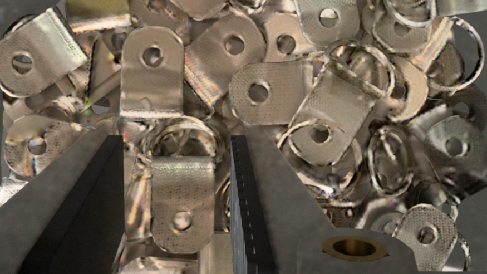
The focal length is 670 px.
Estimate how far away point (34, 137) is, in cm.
15.6
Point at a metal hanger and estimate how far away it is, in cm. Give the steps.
Position in the image: (194, 186)
Edge pixels: (184, 116), (184, 253)
Span in pixels = 253 - 116 = 137 px
Real span ≈ 3.0 cm
Distance = focal length * real span / span in pixels = 670 * 3.0 / 137 = 14.7 cm
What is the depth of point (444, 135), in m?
0.16
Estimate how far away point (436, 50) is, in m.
0.16
